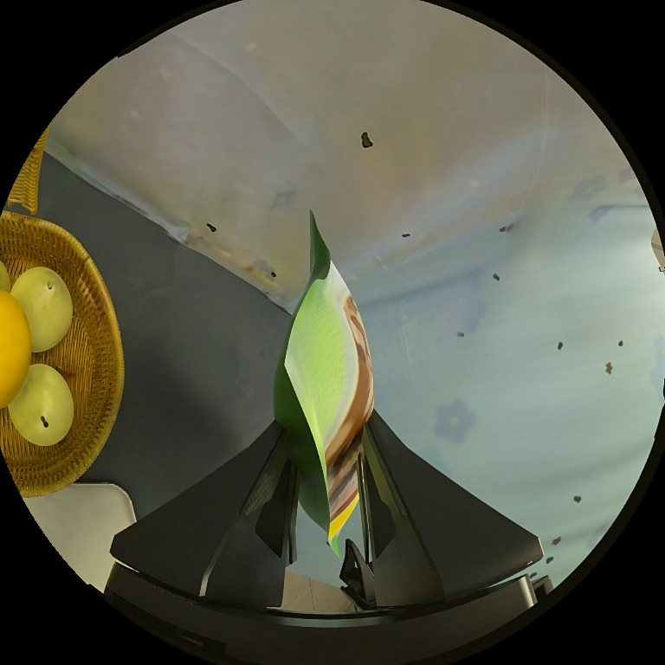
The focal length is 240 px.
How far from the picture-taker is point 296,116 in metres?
0.166

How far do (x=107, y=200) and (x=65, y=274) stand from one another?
0.449 ft

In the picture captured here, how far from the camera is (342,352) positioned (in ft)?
0.209

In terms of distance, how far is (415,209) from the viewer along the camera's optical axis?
25.4 centimetres

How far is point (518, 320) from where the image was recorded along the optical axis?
384 millimetres

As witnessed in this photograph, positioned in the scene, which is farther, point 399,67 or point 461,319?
point 461,319

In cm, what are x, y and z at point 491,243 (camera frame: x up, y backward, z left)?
(16.8, -37.0, -30.1)

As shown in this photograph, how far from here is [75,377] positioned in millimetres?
151

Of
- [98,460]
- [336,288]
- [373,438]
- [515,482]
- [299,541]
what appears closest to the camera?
[373,438]

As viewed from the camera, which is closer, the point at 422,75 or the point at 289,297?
the point at 422,75

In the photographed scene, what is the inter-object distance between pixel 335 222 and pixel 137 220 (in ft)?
0.929

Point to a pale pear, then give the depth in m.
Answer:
(67, 402), 0.105 m

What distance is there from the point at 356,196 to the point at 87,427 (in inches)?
15.26

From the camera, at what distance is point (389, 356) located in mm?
474

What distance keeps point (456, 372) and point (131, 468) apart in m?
0.528

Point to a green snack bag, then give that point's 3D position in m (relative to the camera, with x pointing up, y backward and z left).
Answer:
(339,361), at (-0.007, -0.061, -0.002)

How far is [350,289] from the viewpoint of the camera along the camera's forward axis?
1.478 feet

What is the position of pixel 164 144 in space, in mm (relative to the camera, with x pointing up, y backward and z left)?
(199, -156, 178)

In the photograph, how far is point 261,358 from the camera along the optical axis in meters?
0.433
